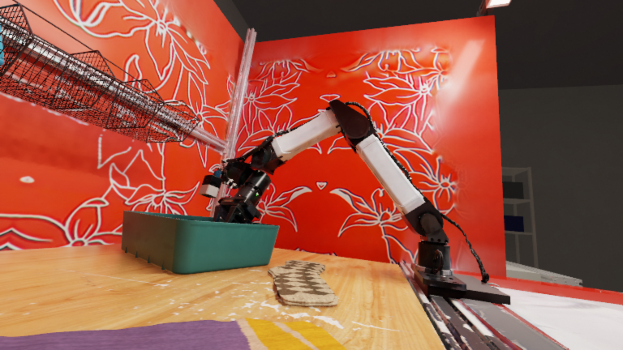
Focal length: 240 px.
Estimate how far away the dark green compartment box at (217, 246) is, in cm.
51.3
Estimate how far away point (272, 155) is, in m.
0.63
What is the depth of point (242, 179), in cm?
65.0
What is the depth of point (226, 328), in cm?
21.1
